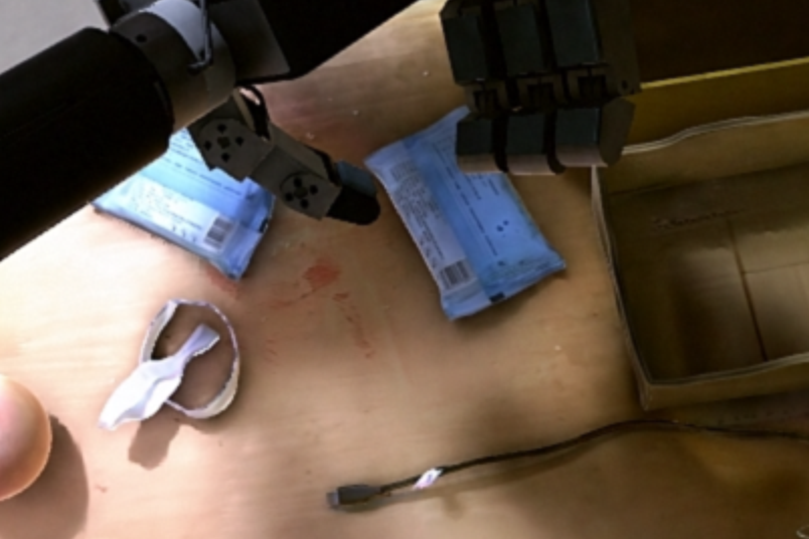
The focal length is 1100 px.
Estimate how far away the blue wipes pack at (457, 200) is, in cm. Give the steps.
Physical size ≈ 12.3 cm
Edges: (420, 130), (510, 297)
Size in the image = √((510 - 420)² + (297 - 130)²) = 190 px
Distance = focal length × physical size / size in the image = 1100 × 12.3 / 190 = 71.2 cm
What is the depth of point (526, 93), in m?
0.505
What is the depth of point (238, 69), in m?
0.377
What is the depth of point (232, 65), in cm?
37.6
